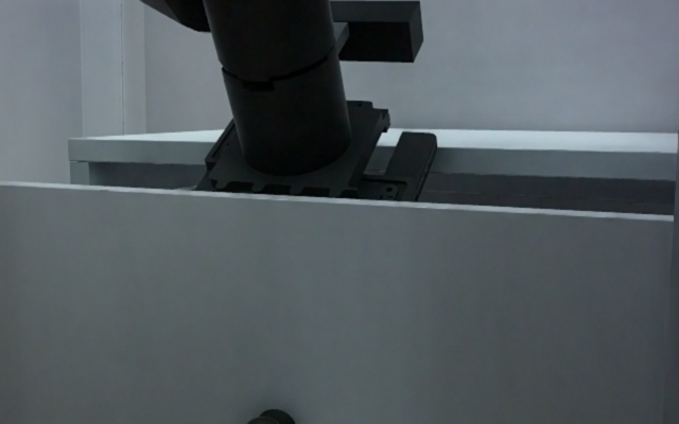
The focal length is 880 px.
Query: Next: the spot at pixel (347, 365) or the spot at pixel (438, 7), which is closer to the camera?
Result: The spot at pixel (347, 365)
Query: For this image, is the camera closer to the spot at pixel (499, 66) or not, when compared with the spot at pixel (316, 30)?
Result: No
Query: Work out how far the spot at pixel (410, 400) is from the camera's viewpoint.
Result: About 14.4 inches
Query: Looking at this photo, what's the depth of the spot at pixel (199, 368)?
Result: About 15.7 inches
